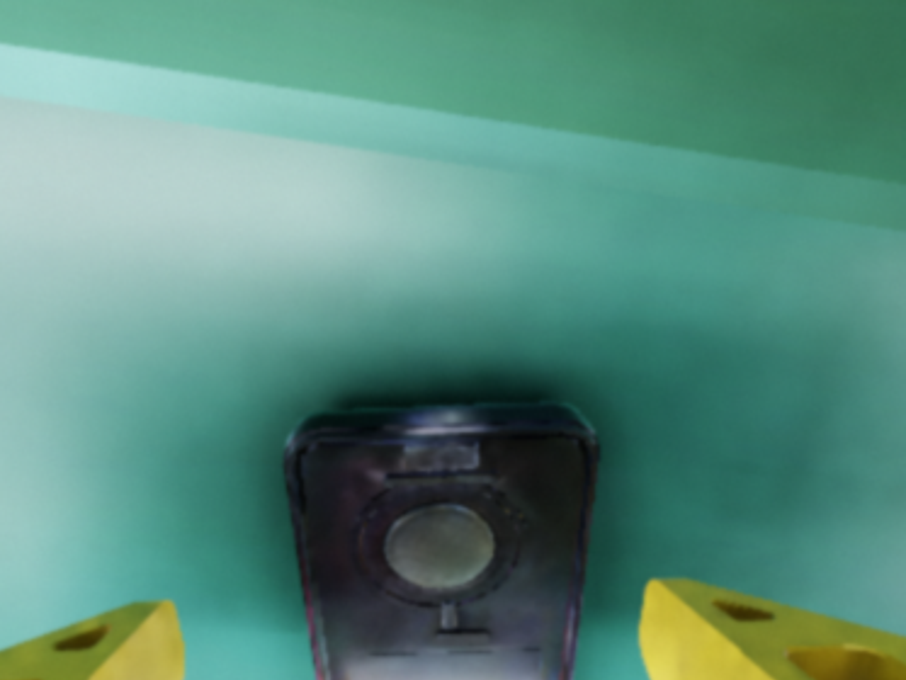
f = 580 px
Operator: Looking down the gripper's axis, how far ahead of the tips is pixel x=304, y=409? Use cm.
Robot: 1.5 cm
Operator: Is the tool tip left of pixel x=256, y=423?
Robot: no
Operator: What side-to-side motion aligns the claw with pixel x=700, y=367? Use cm.
Robot: right 4.5 cm
Operator: Pixel x=256, y=423 — depth? Use cm.
Robot: 9.3 cm
Operator: how much do i slide the jaws over and up or down so they're lined up on pixel x=304, y=409
Use cm.
Robot: left 1.7 cm, up 2.8 cm
Operator: Pixel x=700, y=367: how far in front of the fingers, along the direction the hand points? Use cm.
Robot: 1.4 cm
